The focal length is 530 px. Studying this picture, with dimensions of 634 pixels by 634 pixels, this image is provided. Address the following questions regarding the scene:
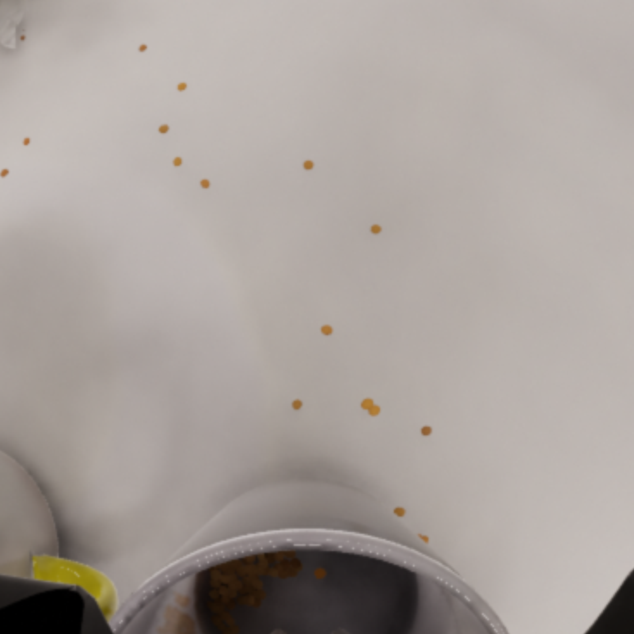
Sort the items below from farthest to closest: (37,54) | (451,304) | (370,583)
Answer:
1. (37,54)
2. (451,304)
3. (370,583)

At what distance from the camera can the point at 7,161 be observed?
0.206 m

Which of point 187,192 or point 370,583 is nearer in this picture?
point 370,583

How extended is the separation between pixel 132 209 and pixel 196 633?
16.1 cm

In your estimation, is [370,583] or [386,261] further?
[386,261]

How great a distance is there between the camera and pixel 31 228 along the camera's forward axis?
20.0 centimetres

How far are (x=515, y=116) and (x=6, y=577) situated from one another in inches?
9.63

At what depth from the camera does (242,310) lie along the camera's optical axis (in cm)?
19.4

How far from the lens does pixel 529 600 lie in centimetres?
17.5

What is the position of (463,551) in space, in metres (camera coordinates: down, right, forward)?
(0.087, 0.056, 0.179)

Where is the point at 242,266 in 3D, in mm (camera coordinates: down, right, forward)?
(-19, -28, 198)

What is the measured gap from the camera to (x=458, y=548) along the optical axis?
17.9 cm

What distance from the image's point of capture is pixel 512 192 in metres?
0.207

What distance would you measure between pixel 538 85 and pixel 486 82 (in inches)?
1.05

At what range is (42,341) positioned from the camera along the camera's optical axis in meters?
0.191

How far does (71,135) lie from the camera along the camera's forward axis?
0.684 ft

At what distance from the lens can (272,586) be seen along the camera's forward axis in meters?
0.167

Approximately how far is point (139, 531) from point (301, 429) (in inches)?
2.86

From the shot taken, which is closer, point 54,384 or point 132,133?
point 54,384

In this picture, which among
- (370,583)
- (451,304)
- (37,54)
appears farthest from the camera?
(37,54)

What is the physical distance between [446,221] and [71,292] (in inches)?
5.95

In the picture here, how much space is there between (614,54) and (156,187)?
23.9 cm

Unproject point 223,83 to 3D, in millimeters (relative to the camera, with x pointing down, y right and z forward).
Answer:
(-103, -40, 214)
